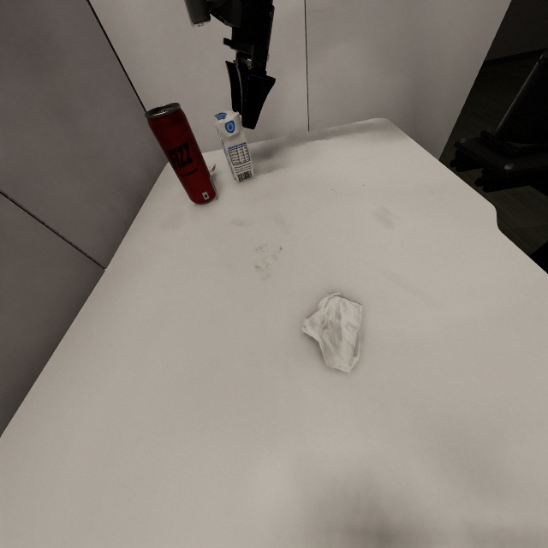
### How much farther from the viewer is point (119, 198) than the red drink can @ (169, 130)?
Approximately 8.2 centimeters.

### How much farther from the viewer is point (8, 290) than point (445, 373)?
Approximately 4.1 centimeters.

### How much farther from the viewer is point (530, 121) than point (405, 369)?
Approximately 9.7 centimeters.

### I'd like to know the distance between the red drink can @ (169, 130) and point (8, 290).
Approximately 27.4 centimeters.

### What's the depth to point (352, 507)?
Approximately 13.3 centimeters.

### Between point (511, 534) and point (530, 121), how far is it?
Approximately 45.3 centimeters.

